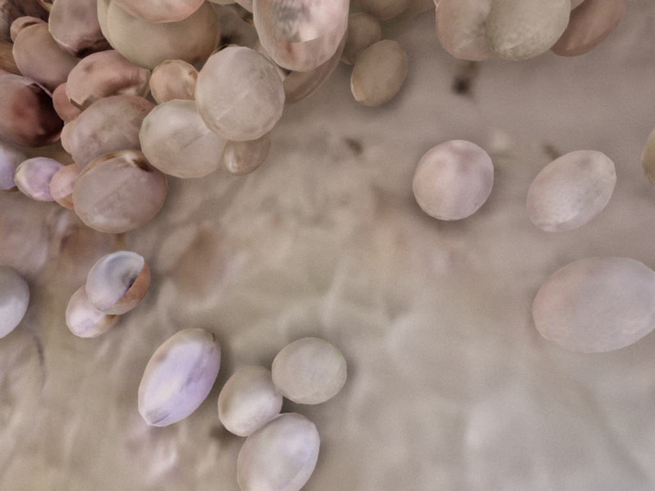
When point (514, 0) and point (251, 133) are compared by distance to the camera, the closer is point (514, 0).
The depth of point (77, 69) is 22.4 centimetres.
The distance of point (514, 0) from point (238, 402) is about 21.2 centimetres.
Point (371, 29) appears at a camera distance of 20.0 centimetres.
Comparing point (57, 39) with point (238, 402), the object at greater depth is point (57, 39).
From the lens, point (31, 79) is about 25.2 centimetres away.
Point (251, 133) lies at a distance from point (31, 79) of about 20.5 centimetres.
